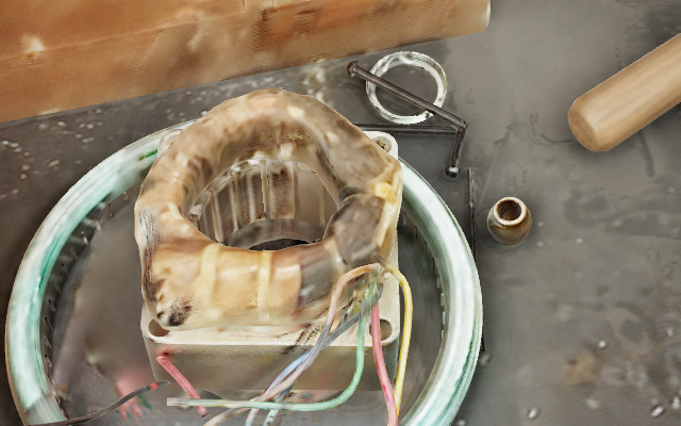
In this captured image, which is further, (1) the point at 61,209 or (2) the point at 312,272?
(1) the point at 61,209

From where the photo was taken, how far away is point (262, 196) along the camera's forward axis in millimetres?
510

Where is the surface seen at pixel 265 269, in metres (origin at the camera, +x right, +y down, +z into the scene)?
(-0.022, 0.016, 0.440)

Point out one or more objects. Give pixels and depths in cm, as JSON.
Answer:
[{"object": "dark metal rod", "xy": [452, 169], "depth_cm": 54.8}, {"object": "ring", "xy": [421, 59], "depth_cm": 57.9}, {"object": "wooden handled hammer", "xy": [626, 101], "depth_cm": 54.0}, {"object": "copper wound stator coil", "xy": [185, 219], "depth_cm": 45.7}, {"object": "thin dark rod", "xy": [469, 199], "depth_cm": 54.5}, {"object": "long dark screw", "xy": [385, 129], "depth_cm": 56.1}]

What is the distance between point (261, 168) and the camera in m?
0.50

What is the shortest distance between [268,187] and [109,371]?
0.08 meters

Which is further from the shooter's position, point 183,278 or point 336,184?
point 336,184

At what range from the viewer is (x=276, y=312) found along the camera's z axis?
45.0 cm

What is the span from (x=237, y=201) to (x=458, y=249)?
76mm

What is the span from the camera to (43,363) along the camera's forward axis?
1.650ft

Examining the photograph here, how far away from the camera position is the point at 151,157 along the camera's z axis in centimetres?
54.0

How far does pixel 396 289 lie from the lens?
0.47m

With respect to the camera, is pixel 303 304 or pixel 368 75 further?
pixel 368 75

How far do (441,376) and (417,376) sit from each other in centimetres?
2.1

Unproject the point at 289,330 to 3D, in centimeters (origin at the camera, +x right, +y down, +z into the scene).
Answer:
(-1.5, 3.6, 46.3)

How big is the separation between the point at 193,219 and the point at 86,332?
69 millimetres

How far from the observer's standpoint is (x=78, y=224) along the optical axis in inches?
20.88

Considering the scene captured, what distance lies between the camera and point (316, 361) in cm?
47.1
